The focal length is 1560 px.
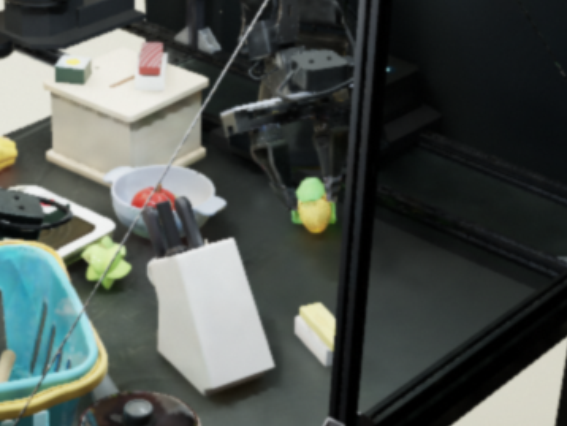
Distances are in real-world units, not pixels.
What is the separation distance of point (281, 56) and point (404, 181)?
0.422m

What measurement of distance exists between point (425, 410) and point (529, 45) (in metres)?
0.563

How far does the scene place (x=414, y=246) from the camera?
1840 millimetres

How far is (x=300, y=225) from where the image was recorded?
1.873 m

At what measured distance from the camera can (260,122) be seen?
161.4 centimetres

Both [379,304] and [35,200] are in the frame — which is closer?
[35,200]

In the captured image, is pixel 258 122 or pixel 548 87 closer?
pixel 258 122

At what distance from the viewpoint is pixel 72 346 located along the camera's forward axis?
145.4cm

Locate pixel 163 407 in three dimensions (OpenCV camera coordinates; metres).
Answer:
(-0.113, 0.184, 1.467)

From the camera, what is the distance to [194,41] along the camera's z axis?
228.4 centimetres

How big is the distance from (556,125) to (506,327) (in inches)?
14.70

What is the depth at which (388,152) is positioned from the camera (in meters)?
2.019

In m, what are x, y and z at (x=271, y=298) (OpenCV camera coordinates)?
(-0.013, 0.095, 1.727)

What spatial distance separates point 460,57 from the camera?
2.024 metres

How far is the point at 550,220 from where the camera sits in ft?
6.274

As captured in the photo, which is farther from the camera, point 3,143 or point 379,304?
point 3,143

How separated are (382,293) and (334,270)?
0.070 meters
